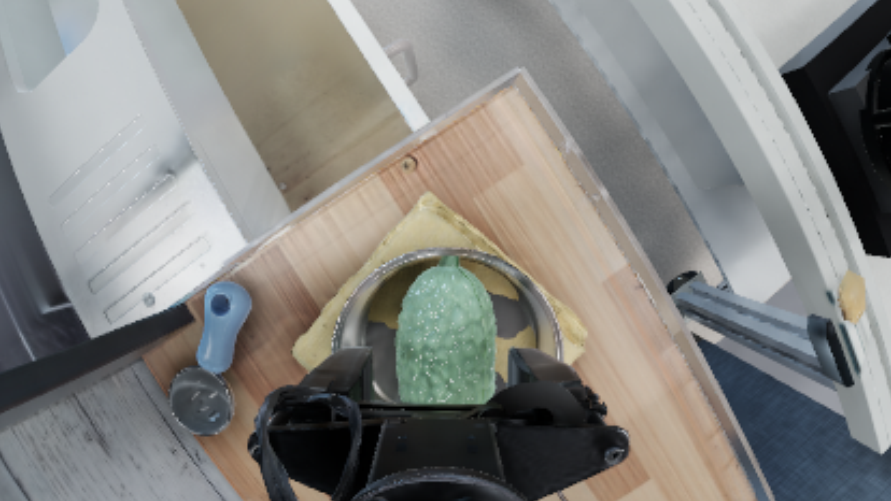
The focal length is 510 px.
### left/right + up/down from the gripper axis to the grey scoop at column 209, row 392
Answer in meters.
Left by 0.120 meters, down by 0.037 meters

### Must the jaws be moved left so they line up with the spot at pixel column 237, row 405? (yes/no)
Yes

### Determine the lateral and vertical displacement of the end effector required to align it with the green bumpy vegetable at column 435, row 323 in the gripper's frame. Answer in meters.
Left by 0.002 meters, up by 0.018 meters

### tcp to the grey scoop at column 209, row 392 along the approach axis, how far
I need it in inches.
2.1 inches

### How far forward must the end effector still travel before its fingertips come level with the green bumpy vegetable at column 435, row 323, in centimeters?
0.7 centimeters

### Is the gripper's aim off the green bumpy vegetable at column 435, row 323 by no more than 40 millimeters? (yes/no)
Yes

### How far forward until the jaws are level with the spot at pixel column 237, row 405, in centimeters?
5.4 centimeters

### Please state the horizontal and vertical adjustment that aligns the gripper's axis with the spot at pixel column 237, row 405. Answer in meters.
Left by 0.105 meters, down by 0.043 meters

